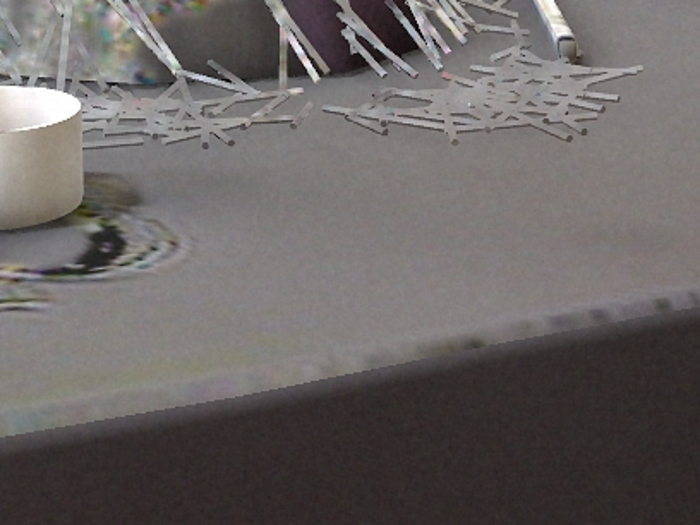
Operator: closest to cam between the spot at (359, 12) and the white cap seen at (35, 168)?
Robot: The white cap seen at (35, 168) is closer.
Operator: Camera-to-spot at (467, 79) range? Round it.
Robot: I'd say 67cm.
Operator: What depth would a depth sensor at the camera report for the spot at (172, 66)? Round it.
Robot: Maybe 67cm.
